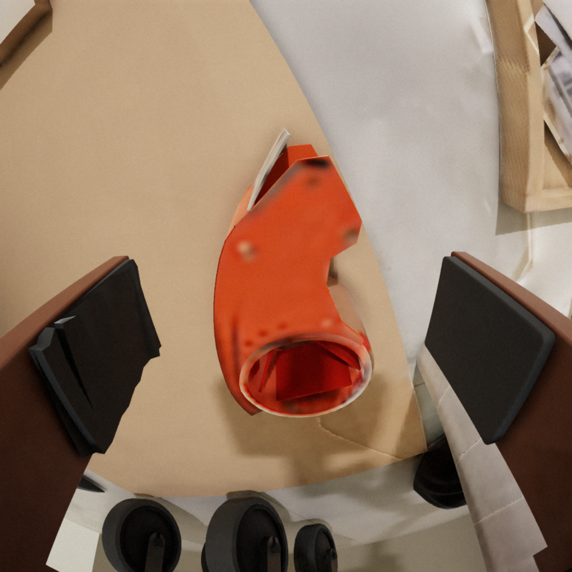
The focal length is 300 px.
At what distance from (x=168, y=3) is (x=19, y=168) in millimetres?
143

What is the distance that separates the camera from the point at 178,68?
0.383 feet

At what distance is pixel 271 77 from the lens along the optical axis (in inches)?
4.86

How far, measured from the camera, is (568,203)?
13.4cm

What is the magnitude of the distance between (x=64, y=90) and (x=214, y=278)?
0.16 m

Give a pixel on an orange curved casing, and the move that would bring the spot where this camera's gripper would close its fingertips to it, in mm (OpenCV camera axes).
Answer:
(256, 298), offset (-14, 0, 60)

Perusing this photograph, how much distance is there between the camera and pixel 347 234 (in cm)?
11.2

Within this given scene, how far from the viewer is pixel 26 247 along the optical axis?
0.544 ft

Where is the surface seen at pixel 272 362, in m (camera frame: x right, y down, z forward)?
(-0.010, 0.055, 0.207)

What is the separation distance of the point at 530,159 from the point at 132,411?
0.41 m

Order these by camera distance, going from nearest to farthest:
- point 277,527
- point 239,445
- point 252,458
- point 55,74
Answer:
point 55,74 → point 239,445 → point 252,458 → point 277,527

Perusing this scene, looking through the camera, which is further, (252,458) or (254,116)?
(252,458)

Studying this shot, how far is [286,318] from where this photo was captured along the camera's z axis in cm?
13.4

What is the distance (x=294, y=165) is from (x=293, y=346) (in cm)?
15.3

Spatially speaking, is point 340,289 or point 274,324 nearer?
point 274,324

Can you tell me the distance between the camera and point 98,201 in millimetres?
154

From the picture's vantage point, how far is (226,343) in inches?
5.60

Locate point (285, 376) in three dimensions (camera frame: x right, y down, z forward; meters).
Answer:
(-0.001, 0.061, 0.193)
